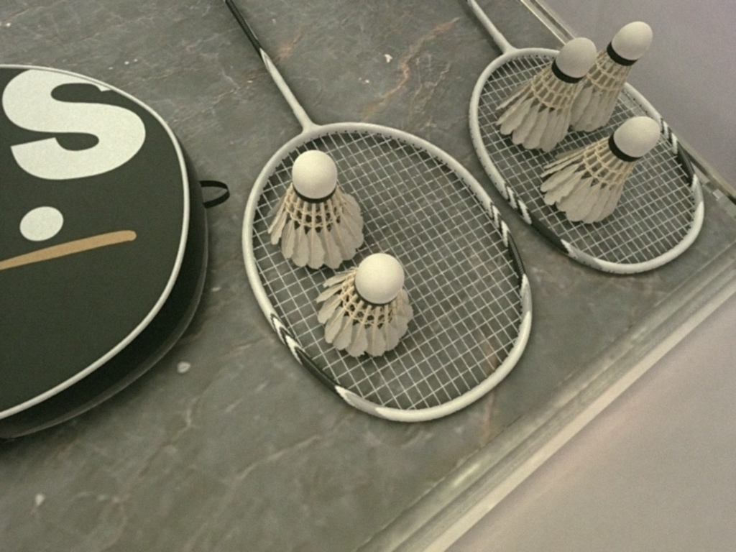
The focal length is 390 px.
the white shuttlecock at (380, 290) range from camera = 20.3 cm
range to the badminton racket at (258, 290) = 26.9 cm
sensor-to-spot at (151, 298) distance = 22.3 cm
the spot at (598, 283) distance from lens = 32.0 cm
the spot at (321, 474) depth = 24.4 cm
